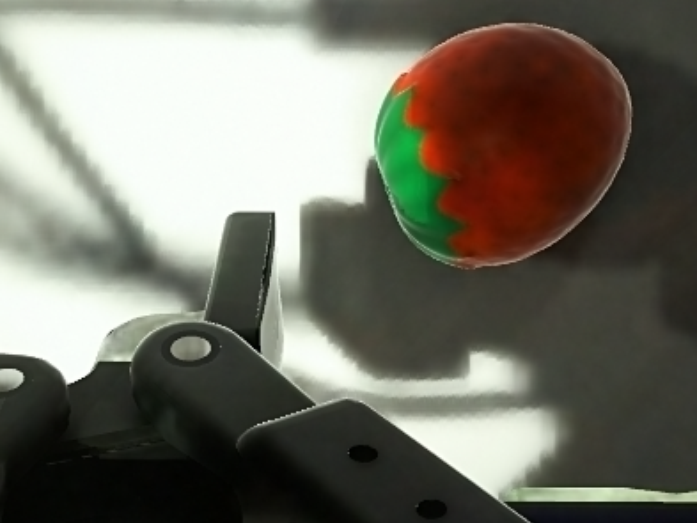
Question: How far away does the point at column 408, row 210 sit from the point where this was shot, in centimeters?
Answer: About 20.6 centimeters.

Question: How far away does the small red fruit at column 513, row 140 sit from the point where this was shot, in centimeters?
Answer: About 19.3 centimeters.

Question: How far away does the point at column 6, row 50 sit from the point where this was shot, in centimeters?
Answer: About 22.8 centimeters.

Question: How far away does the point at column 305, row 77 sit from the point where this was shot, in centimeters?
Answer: About 23.1 centimeters.

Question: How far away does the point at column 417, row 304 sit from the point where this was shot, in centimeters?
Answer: About 25.4 centimeters.

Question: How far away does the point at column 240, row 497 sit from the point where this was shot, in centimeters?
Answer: About 10.1 centimeters.

